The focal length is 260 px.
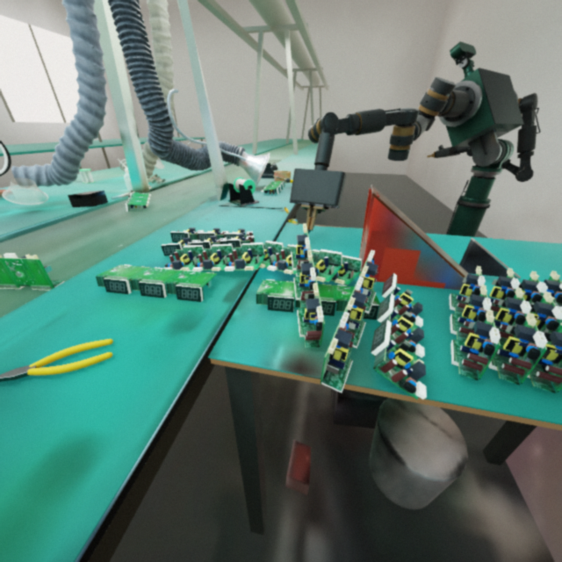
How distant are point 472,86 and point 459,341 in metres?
1.249

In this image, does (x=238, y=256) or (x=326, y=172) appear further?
(x=326, y=172)

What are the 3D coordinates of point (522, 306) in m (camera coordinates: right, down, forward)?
(0.329, 0.035, 0.348)

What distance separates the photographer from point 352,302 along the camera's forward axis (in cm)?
33.1

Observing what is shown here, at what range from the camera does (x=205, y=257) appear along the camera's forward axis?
0.558 meters

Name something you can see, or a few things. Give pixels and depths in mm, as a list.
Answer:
- grey bucket [413,448]: 711 mm
- green circuit board [239,262]: 498 mm

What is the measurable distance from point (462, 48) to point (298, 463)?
72.57 inches

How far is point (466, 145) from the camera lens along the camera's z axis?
49.82 inches

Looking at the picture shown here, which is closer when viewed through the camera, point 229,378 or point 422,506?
point 229,378

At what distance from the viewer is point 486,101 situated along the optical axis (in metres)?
1.074

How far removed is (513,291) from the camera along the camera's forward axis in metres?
0.398

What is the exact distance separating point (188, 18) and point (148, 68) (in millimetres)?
200

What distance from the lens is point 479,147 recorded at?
1.202 m

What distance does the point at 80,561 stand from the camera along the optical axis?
192 millimetres

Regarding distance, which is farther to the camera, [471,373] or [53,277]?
[53,277]

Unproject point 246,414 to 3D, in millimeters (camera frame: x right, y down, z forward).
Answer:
(-59, 227, 435)

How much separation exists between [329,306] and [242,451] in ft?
1.120

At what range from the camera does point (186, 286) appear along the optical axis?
443 mm
